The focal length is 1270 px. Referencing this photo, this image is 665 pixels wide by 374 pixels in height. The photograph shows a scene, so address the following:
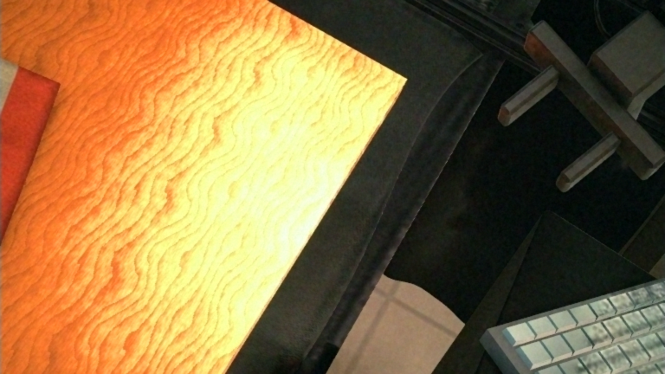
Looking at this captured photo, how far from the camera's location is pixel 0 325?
0.590 meters

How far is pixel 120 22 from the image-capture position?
2.520 feet

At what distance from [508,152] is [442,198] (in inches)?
4.13

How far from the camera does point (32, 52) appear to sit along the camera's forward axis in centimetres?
72.3

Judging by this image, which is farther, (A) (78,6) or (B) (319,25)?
(B) (319,25)

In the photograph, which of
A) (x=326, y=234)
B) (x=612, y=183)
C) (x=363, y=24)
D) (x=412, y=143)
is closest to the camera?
(x=326, y=234)

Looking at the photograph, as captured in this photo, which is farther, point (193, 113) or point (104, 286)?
point (193, 113)

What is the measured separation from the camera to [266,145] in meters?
0.739

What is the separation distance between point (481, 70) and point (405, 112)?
0.350 feet

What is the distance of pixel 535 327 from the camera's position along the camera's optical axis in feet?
3.899

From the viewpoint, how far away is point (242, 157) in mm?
724

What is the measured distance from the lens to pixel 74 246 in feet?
2.090

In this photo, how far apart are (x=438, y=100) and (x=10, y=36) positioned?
0.372m

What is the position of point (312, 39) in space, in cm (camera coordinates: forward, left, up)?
(82.4, 1.3, 9.6)

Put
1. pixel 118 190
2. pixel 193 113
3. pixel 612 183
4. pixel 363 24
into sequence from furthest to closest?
pixel 612 183 → pixel 363 24 → pixel 193 113 → pixel 118 190

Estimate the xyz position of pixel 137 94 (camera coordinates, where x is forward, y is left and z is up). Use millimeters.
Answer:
(729, 112, 53)

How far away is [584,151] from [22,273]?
856 millimetres

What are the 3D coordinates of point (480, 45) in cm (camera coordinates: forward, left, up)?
(105.8, -12.3, 11.8)

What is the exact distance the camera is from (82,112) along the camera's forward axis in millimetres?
704

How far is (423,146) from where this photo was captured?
941 millimetres

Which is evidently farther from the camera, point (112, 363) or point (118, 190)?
point (118, 190)

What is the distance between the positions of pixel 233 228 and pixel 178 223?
30 mm

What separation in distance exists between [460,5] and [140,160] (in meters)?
0.436
